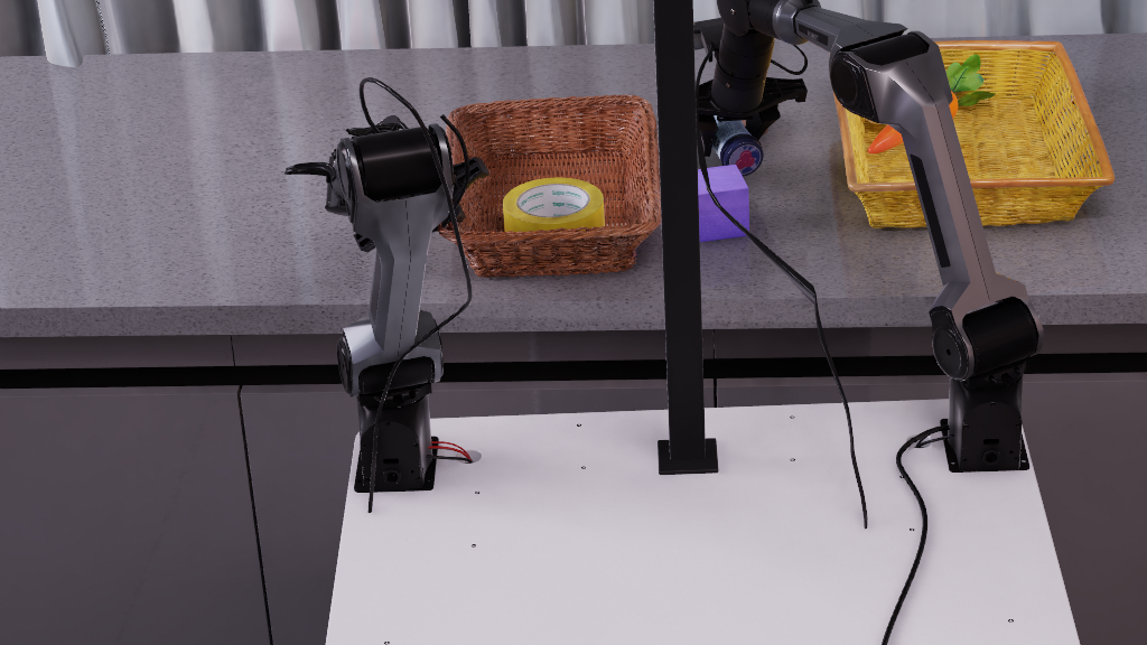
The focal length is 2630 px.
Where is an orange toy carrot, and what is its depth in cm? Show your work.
Location: (956, 75)
Edges: (955, 61), (973, 104)
Size in the image = √((973 − 955)² + (104 − 61)²) = 47 px
True size ≈ 5.5 cm
Depth = focal length × true size / size in the image = 2630 × 5.5 / 47 = 307.8 cm
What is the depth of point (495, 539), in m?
2.547
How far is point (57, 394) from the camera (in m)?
2.912
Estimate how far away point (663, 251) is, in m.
2.523
